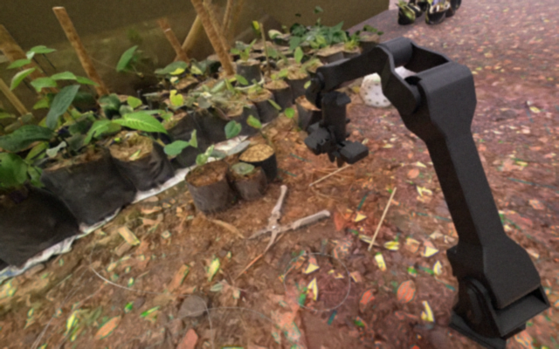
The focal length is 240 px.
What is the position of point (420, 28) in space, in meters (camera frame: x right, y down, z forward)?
(0.932, -0.967, 1.562)

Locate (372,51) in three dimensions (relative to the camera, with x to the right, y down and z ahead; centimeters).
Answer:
(13.5, -17.9, 34.3)

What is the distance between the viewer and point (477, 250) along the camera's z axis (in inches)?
11.88

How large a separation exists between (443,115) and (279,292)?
1.351ft

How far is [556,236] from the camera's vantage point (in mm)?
468

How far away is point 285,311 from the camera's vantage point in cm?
44.1

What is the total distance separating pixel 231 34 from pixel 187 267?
1.168 metres

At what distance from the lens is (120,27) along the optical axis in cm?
90.0

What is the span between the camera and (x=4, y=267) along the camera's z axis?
0.549 metres

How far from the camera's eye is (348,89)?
3.514ft

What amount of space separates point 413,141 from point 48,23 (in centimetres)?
125.1

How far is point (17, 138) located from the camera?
50.3 centimetres

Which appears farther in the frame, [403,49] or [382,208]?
[382,208]

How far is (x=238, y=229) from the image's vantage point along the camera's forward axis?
59.4cm

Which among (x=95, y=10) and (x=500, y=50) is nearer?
(x=95, y=10)

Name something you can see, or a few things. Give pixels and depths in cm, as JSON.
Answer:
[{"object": "potted plant", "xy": [87, 188], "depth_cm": 56.5}]

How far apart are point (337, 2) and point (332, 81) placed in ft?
5.230

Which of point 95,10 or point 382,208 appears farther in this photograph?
point 95,10
